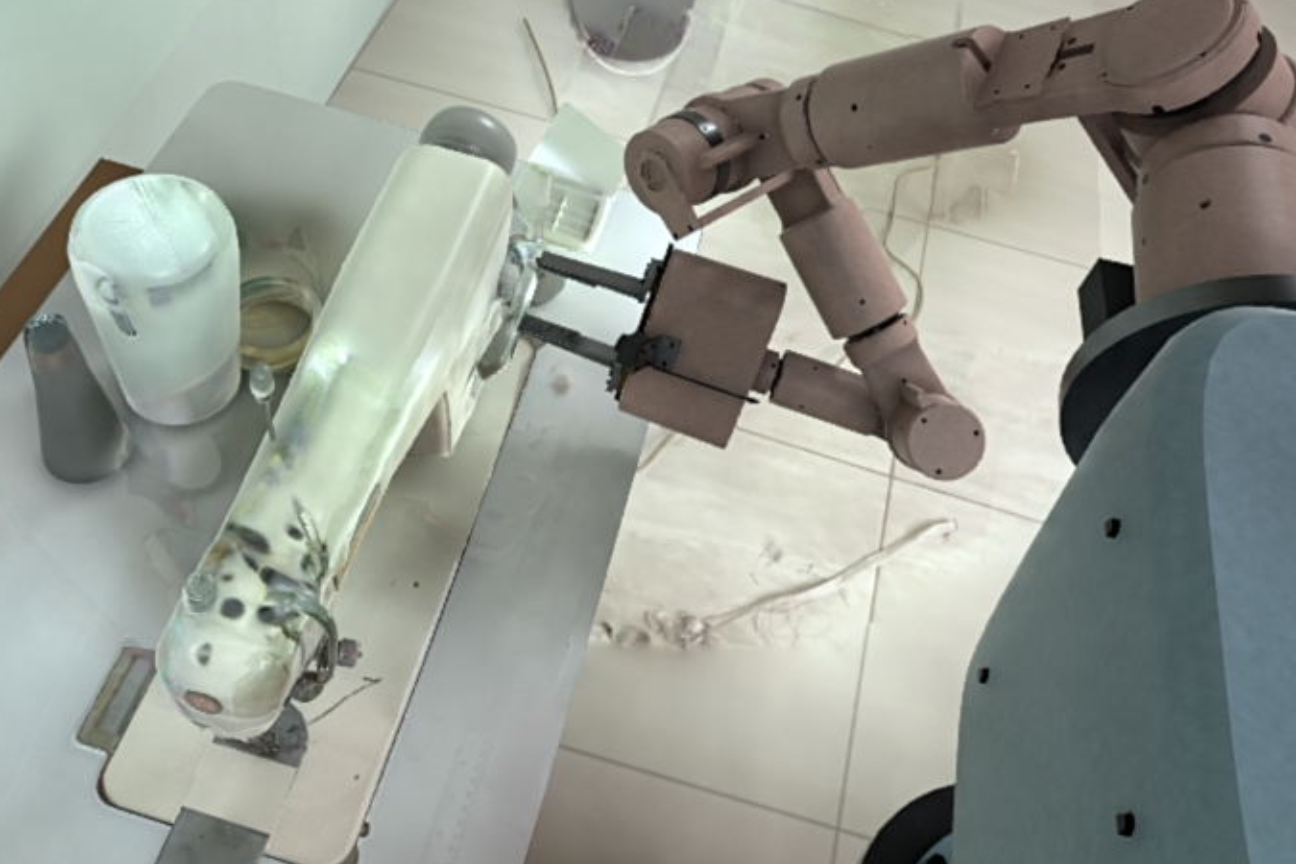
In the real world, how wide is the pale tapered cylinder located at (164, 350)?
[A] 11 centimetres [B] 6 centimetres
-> [A] 11 centimetres
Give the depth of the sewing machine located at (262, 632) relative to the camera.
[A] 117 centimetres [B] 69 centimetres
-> [B] 69 centimetres
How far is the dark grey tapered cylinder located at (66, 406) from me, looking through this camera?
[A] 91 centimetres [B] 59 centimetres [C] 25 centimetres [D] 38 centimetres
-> [A] 91 centimetres
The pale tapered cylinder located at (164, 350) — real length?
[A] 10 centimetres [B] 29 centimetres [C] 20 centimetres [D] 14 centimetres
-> [C] 20 centimetres
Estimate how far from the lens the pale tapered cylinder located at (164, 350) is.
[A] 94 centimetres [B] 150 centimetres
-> [A] 94 centimetres
